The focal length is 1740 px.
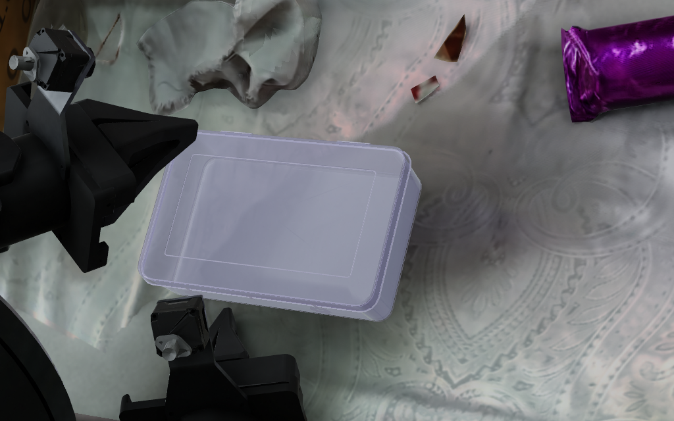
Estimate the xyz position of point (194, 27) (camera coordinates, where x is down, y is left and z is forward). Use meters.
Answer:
(-0.117, 0.091, 1.117)

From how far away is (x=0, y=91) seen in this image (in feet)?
3.813

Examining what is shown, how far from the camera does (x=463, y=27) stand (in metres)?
1.077

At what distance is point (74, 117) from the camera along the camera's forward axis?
3.258ft

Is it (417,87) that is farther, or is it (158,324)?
(417,87)

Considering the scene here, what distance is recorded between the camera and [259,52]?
1.090 m

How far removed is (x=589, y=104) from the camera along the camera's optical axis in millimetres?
1020

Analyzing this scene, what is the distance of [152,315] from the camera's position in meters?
0.919

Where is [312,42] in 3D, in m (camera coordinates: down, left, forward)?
(-0.107, 0.016, 1.108)

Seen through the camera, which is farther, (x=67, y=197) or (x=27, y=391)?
(x=67, y=197)

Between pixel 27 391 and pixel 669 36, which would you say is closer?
pixel 27 391

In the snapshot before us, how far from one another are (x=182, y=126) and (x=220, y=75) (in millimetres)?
89

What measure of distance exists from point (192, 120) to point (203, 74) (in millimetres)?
72

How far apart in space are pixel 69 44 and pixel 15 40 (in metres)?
0.257

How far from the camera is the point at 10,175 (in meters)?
0.954

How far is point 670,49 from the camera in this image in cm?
100.0

